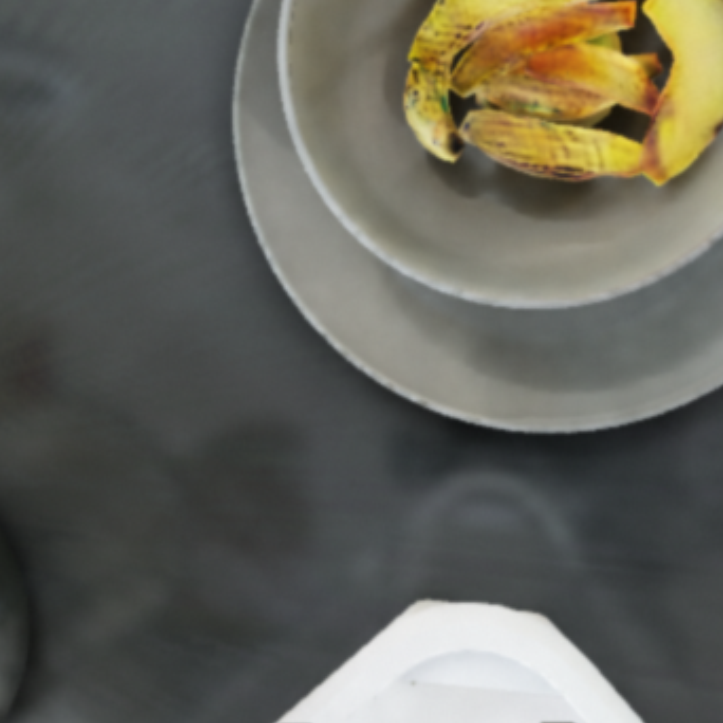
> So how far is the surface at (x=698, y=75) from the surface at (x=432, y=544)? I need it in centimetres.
It's about 17.3 cm.
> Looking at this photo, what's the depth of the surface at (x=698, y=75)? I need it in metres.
The depth is 0.263 m.
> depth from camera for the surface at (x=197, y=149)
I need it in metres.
0.331 m or so.
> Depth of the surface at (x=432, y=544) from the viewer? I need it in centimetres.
About 32.3 cm from the camera.
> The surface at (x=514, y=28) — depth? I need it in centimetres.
Its depth is about 28.1 cm.
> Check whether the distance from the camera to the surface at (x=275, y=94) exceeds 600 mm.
no
